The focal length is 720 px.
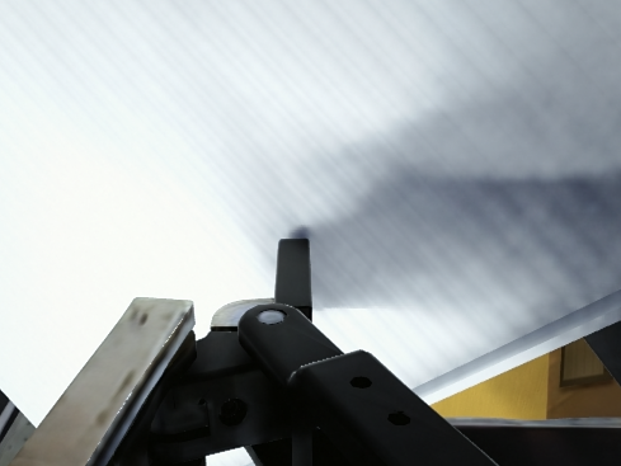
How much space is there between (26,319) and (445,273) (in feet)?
0.54

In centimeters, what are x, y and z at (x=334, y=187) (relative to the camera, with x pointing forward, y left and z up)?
(15.5, -0.5, 1.0)

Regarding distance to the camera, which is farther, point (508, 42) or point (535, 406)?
point (535, 406)

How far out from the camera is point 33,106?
0.19 m

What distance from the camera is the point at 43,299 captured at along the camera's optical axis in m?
0.24

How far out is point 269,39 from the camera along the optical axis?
143 millimetres

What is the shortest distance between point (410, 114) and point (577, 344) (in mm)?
457

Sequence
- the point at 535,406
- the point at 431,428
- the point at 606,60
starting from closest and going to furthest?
the point at 431,428, the point at 606,60, the point at 535,406

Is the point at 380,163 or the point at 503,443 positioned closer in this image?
the point at 503,443

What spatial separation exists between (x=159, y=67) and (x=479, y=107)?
7.3 centimetres

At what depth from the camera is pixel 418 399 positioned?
94 millimetres

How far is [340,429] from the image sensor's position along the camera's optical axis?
9.2 centimetres

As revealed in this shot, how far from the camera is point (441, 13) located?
0.12 m

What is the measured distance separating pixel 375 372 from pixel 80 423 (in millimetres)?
39

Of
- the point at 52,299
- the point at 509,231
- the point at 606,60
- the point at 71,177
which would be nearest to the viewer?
the point at 606,60

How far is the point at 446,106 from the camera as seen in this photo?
133mm

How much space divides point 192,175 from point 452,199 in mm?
65

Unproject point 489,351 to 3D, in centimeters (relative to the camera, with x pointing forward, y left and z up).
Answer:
(15.8, -3.8, -2.5)

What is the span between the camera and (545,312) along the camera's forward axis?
0.482 ft

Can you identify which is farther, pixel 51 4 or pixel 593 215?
pixel 51 4

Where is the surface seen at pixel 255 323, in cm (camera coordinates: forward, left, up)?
(12.2, 0.9, -1.5)

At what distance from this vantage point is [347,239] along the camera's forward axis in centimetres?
16.1

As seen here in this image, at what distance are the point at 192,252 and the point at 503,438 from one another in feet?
0.36
